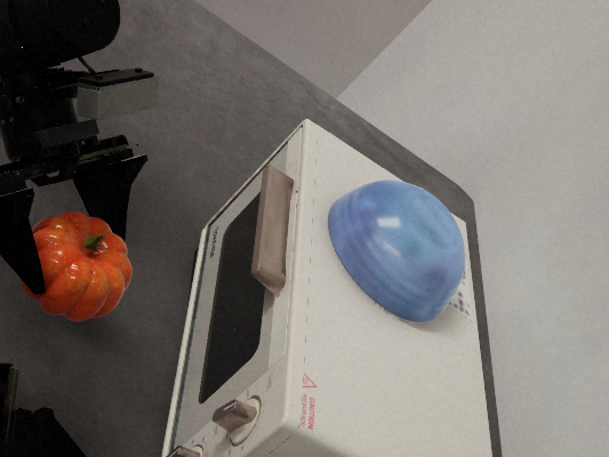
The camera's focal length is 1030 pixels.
The distance from the camera to the spot at (495,361) is 1.31 meters.
Relative to the camera, the spot at (355,141) sits at a depth of 1.43 meters.
The 3D distance between the orange pumpkin at (74,288) and the blue bowl at (378,251) comes to 0.24 meters.
The camera depth at the blue bowl at (378,251) is 0.84 meters.
Comparing how far the orange pumpkin at (74,288) and the spot at (187,400) are from the camera, the farther is the spot at (187,400).
Along the camera's viewing axis, the spot at (397,105) is 1.98 meters out.
From where the picture was taken, the spot at (407,178) is about 1.46 meters away.
